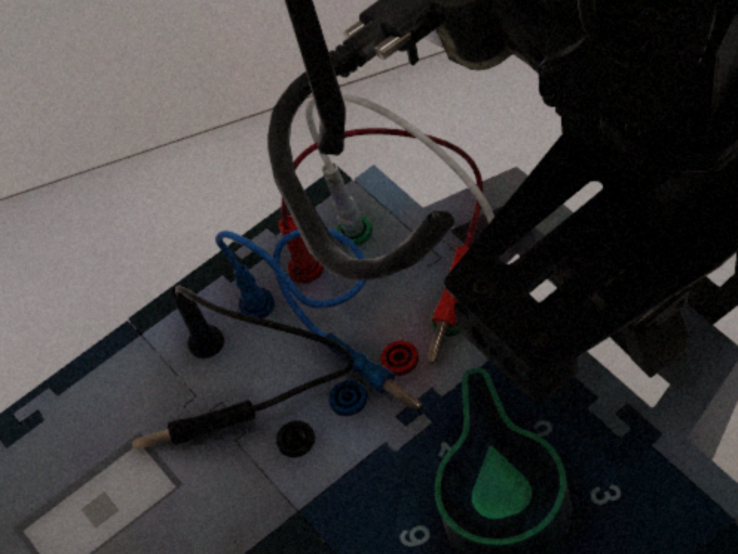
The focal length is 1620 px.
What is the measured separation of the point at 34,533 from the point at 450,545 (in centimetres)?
14.5

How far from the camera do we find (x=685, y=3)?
36.7 cm

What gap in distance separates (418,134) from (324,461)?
120 mm

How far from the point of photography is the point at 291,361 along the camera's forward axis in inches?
22.55

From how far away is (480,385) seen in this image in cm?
52.7

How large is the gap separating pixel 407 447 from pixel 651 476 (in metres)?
0.081

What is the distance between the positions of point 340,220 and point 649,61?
0.703 ft

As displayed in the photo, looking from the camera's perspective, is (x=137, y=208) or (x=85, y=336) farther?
(x=137, y=208)

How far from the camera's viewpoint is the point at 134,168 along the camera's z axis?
85.0cm

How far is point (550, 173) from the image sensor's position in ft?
1.591

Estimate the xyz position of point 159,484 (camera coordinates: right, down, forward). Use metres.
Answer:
(-0.072, 0.071, 0.556)

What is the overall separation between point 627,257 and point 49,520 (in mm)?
223

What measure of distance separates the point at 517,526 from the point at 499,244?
0.290ft

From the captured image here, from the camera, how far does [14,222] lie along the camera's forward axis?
32.29 inches

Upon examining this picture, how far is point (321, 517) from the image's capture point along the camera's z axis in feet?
1.752

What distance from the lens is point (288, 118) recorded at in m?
0.466

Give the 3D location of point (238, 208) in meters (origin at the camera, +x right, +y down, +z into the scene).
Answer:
(-0.067, -0.035, 0.829)

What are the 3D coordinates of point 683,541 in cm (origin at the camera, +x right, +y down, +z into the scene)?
(9.8, 8.2, 50.4)

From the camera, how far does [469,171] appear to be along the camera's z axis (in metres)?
0.852
